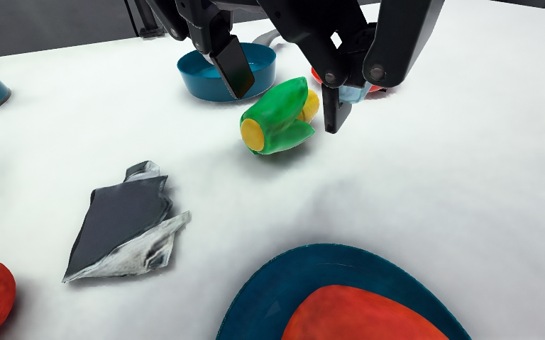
What's the depth of the point at 183,26 in this frame?
(A) 26.0 cm (B) 6.2 cm (C) 12.8 cm
C
What's the depth of the point at 98,200 in this frame?
(A) 25.2 cm (B) 13.4 cm (C) 47.2 cm (D) 88.5 cm
B
What's the depth of the point at 435,313 in this frame?
(A) 8.8 cm (B) 13.3 cm
A
